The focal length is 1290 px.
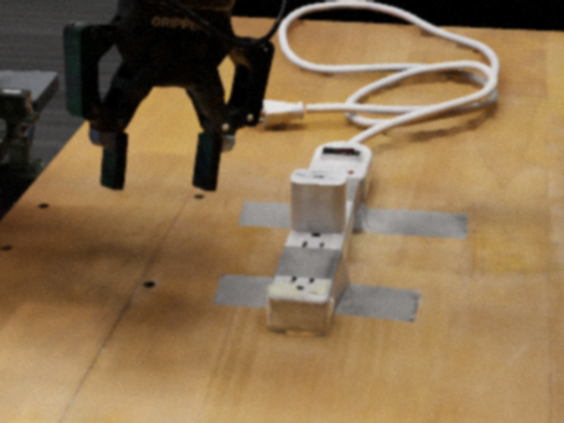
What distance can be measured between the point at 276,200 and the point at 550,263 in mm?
244

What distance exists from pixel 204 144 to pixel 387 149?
371 millimetres

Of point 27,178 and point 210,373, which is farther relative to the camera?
point 27,178

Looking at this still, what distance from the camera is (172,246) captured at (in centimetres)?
102.8

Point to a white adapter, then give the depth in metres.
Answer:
(328, 212), 0.972 metres

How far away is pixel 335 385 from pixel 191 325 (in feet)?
0.416

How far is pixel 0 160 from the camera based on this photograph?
1.184 meters

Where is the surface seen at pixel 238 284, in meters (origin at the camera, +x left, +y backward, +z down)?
(0.033, -0.969, 0.055)

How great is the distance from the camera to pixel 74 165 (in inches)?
46.26

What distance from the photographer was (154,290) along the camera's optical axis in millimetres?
962

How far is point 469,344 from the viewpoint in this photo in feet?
2.915

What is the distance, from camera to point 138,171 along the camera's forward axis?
3.812ft

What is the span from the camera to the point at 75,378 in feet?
2.805

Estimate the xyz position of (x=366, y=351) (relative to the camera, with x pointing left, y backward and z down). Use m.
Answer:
(-0.058, -0.881, 0.096)

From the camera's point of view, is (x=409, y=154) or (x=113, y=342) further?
(x=409, y=154)

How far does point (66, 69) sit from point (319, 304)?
9.30 inches

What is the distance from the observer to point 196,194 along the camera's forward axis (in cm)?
111.5

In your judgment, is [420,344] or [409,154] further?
[409,154]

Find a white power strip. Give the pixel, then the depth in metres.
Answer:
[285,294], 0.898 metres
